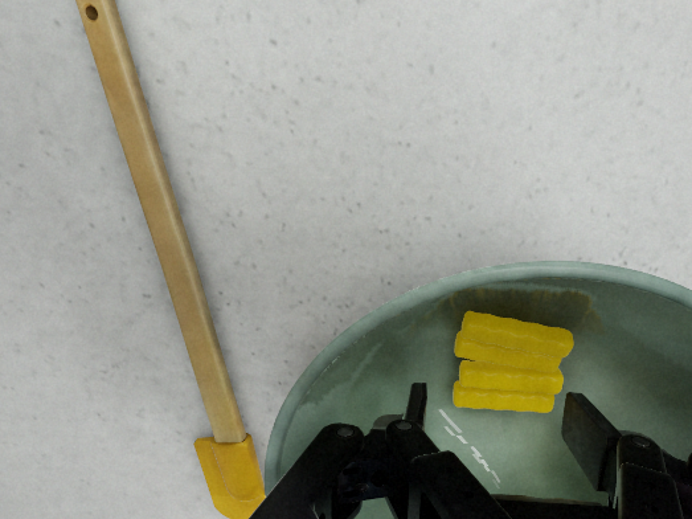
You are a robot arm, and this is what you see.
Report the depth value at the spatula seen at (x=117, y=65). Give it in inches. Tell me briefly. Roughly 6.9 inches.
Work out how far point (x=94, y=216) is from the camera's viewpoint. Give it in inches. Answer in a sentence. The depth is 8.1 inches.
Point (x=151, y=306) closer than point (x=615, y=233)? no
